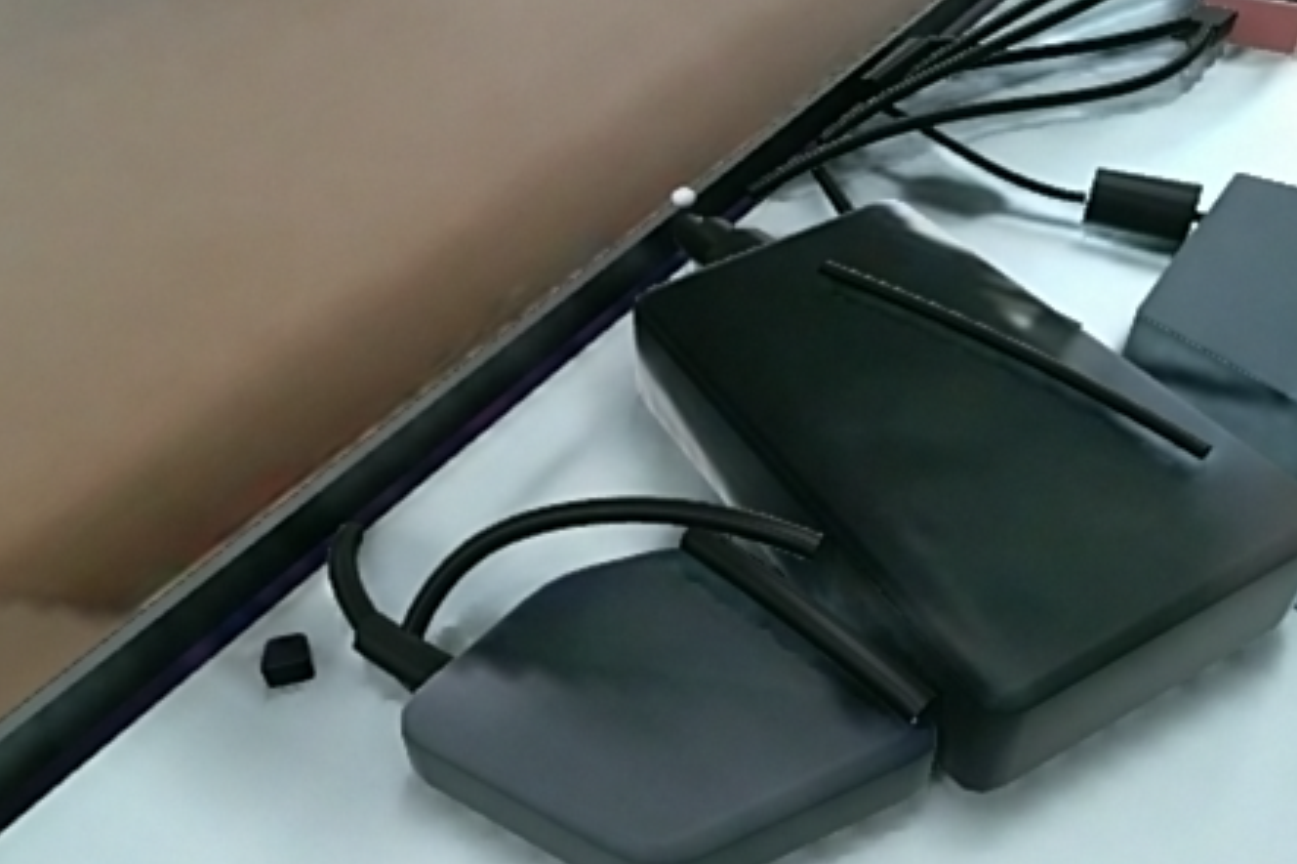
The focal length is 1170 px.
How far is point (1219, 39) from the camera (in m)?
0.449
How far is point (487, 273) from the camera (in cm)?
36.6
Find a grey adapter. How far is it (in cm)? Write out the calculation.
Position in the image: (695, 771)
Edges: (491, 624), (813, 842)
Span in the image = √((813 − 491)² + (842 − 624)²) = 389 px
True span ≈ 8.1 cm
Depth = focal length × true span / span in the image = 1170 × 8.1 / 389 = 24.4 cm
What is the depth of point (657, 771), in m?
0.228
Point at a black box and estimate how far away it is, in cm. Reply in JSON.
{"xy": [1055, 613], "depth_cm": 23.2}
